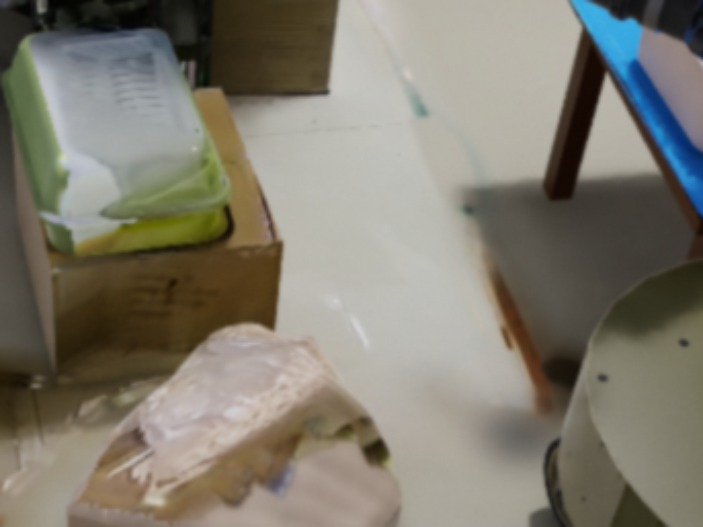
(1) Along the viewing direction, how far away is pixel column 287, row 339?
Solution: 2.09 metres.
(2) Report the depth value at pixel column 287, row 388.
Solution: 2.00 metres.
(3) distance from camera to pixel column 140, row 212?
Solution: 2.05 metres.
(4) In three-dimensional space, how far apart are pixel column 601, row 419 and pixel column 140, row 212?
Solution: 0.67 metres.
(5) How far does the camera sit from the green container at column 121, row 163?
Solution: 2.01 metres.
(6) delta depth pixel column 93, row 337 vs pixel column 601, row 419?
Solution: 0.37 metres.
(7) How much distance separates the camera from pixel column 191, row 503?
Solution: 1.92 metres.
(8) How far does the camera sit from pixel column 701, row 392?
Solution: 1.85 metres.
